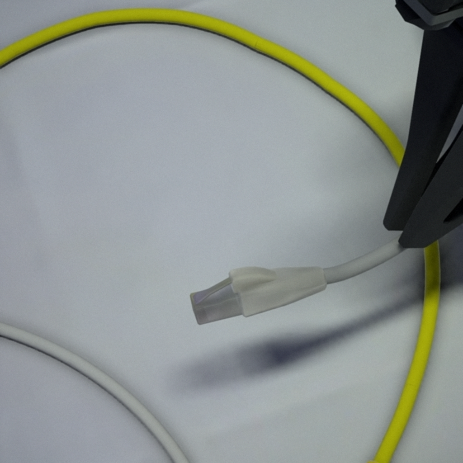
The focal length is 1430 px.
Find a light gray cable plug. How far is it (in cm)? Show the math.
Location: (285, 288)
Endpoints: (191, 303), (325, 275)
Span in the image = sqrt((325 - 191)^2 + (303 - 275)^2) = 137 px
Physical span: about 4.5 cm
Distance from the camera = focal length * physical span / span in the image = 1430 * 4.5 / 137 = 47.0 cm
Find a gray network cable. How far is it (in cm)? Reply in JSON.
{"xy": [366, 259], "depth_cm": 47.5}
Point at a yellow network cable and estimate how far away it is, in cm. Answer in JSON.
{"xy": [230, 31], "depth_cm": 61.0}
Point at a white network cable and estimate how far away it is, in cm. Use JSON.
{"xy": [73, 358], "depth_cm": 53.3}
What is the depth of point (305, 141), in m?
0.585
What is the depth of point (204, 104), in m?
0.598
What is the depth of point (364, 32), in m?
0.614
